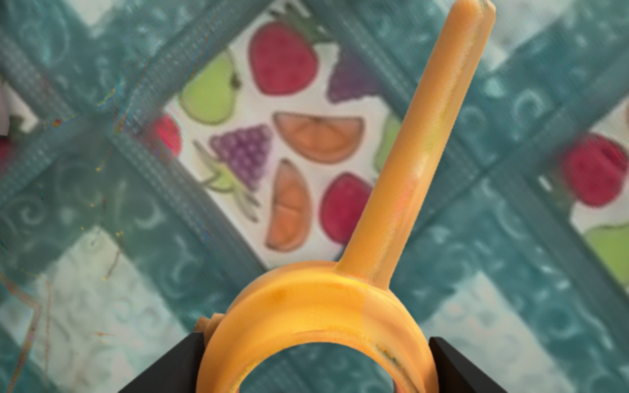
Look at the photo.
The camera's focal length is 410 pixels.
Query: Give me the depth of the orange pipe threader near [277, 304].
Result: 3.6 in.
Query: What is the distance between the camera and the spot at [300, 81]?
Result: 6.0 in.
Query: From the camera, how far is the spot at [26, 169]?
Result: 6.2 in.
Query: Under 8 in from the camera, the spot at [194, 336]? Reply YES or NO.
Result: YES.
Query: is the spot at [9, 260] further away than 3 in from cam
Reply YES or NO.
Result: YES.
